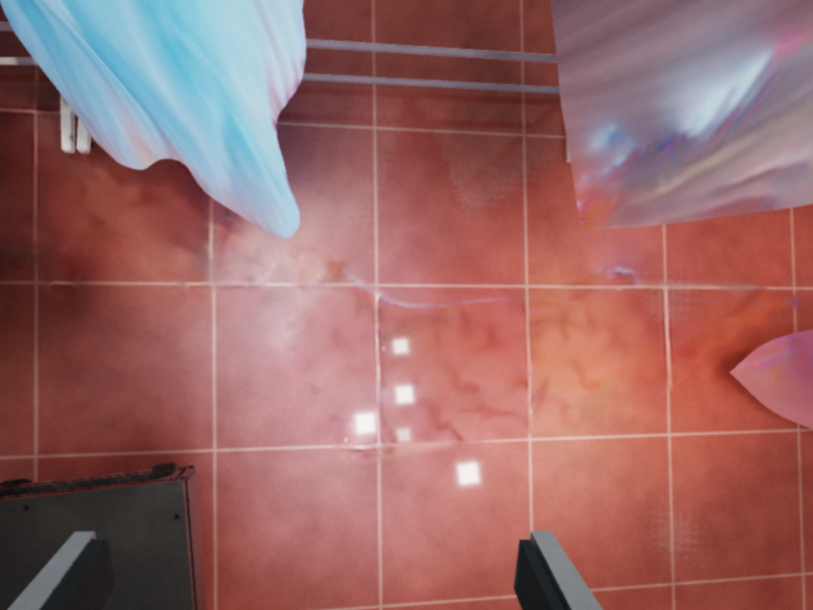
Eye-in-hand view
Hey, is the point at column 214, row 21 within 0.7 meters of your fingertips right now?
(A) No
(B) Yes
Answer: B
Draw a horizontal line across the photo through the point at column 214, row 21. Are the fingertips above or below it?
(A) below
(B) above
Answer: A
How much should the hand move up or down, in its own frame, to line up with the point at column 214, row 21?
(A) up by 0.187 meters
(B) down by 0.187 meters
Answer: A
